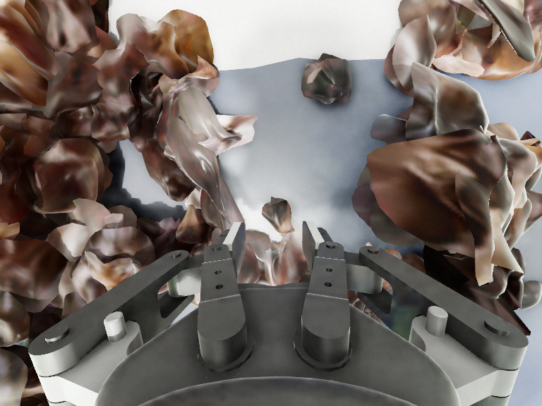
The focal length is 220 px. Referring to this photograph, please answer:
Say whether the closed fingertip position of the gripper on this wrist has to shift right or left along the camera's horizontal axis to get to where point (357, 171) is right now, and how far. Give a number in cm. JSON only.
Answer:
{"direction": "right", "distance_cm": 7.7}

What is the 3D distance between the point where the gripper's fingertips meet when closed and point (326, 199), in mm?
81

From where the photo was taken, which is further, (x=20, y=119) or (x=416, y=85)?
(x=20, y=119)

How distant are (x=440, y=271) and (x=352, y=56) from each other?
0.194 metres

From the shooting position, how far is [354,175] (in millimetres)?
206

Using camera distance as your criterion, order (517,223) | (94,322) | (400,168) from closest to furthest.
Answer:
(94,322)
(400,168)
(517,223)

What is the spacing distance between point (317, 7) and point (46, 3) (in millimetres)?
203

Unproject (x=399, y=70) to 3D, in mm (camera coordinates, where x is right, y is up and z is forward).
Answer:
(103, 106, 180)

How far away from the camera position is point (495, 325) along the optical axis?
0.200ft

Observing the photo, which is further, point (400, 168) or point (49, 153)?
point (49, 153)

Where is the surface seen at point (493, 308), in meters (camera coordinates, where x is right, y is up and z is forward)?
(0.170, -0.081, 0.172)

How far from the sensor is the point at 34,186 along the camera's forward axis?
0.168m

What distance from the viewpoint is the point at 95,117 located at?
0.174 meters

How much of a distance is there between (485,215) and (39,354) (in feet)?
0.523

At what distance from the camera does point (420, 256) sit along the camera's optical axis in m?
0.219

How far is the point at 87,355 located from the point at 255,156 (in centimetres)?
16.9

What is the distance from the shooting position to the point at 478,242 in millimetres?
93

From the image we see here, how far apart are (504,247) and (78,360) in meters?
0.157

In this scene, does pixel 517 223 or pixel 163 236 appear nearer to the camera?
pixel 517 223

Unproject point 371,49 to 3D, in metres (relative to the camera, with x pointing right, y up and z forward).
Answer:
(0.083, 0.127, 0.186)

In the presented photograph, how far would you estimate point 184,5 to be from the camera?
7.22 inches

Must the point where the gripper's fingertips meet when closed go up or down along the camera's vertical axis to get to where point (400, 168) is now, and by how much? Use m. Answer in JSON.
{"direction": "up", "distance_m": 0.041}

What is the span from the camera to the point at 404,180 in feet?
0.364

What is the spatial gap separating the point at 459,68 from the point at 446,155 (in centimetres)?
12.7

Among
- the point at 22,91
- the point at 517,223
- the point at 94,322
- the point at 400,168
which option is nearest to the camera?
the point at 94,322

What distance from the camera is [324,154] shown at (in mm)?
203

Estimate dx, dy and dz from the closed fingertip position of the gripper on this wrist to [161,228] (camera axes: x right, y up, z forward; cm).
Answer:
(-9.4, 0.2, 3.8)
